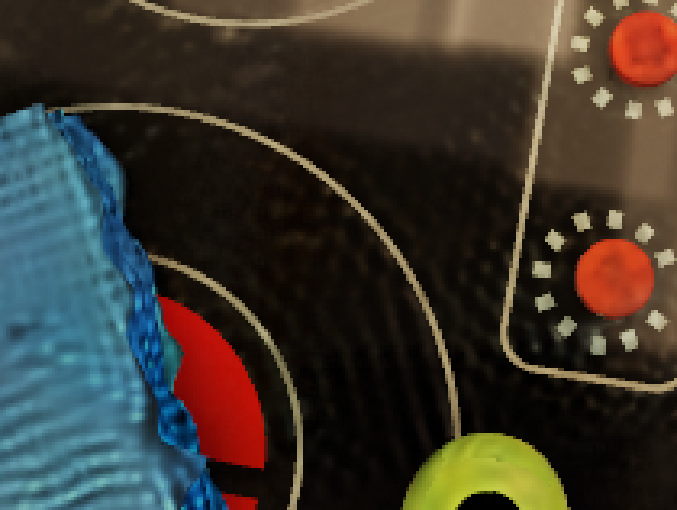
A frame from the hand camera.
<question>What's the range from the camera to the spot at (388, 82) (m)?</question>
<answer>about 0.203 metres</answer>
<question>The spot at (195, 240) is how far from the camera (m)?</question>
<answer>about 0.204 metres</answer>
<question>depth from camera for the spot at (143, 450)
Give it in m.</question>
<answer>about 0.193 metres</answer>
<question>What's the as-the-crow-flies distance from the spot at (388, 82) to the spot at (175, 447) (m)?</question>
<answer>about 0.064 metres</answer>
